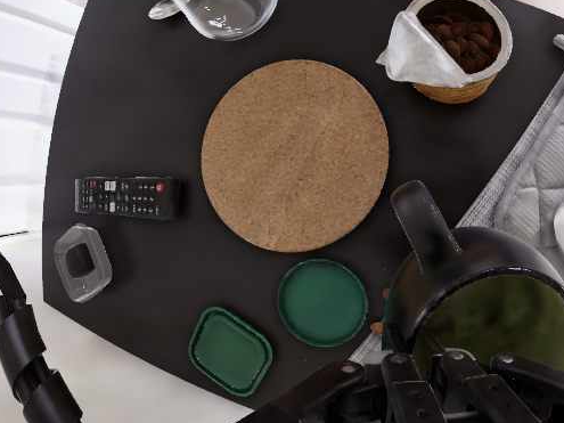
What's the lateral misalignment of the round cork board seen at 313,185 relative to the jaws? I need it in m.

0.048 to the left

Looking down from my wrist, is the can seen at 411,45 off to my left? True or false?

False

Work out whether, in its camera frame, the gripper shifts up or down to point straight at the round cork board.

up

which one closer to gripper, the dark green rectangular lid seen at 240,360 or the black remote control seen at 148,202?

dark green rectangular lid

How long is a straight line from the fingertips to the green round lid seen at 323,312? I need it in m. Just the number.

0.173

